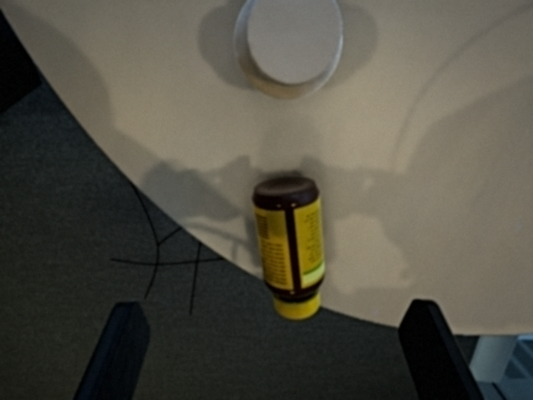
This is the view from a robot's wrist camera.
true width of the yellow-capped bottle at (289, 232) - 1.9 inches
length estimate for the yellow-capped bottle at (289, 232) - 3.9 inches
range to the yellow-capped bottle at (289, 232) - 8.2 inches
